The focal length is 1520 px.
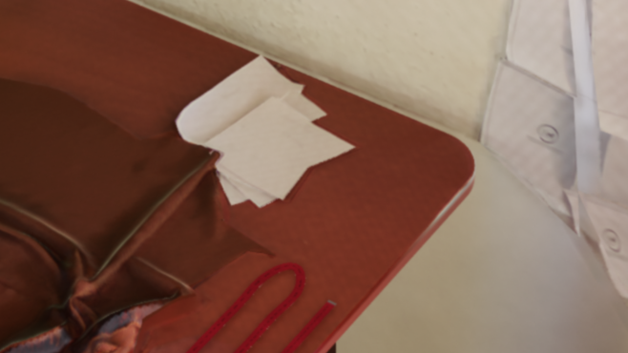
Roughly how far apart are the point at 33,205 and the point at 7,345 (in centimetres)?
26.4

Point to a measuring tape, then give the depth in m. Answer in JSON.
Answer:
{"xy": [261, 330], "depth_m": 1.944}

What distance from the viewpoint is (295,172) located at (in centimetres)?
215.9

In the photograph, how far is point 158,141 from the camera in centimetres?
221.5

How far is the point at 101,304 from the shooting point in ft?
6.454

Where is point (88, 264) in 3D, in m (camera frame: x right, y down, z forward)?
(-0.298, 0.117, 2.003)

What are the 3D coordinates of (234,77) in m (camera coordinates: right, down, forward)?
(-0.120, -0.149, 2.291)

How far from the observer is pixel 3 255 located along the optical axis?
204.7cm

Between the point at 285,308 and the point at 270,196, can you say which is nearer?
the point at 285,308

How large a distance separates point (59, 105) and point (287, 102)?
34.2cm

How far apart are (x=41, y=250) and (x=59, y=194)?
128mm

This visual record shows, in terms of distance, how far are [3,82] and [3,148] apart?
0.152 m

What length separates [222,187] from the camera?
2.141m

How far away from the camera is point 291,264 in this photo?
2.029 m

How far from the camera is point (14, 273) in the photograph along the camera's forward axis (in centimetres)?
202.2

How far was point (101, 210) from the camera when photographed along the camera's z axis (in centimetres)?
211.1

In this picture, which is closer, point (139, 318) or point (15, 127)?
point (139, 318)
